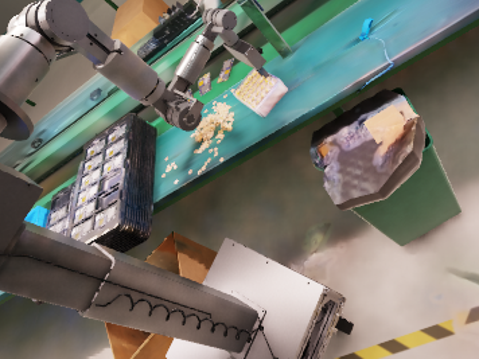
Query: Compute the depth of the waste container in camera coordinates. Say it as you would aloud.
Result: one thousand one hundred seventy-seven millimetres
Query: What's the actual width of the waste container? Say it as you would aloud.
Result: three hundred fifty-seven millimetres
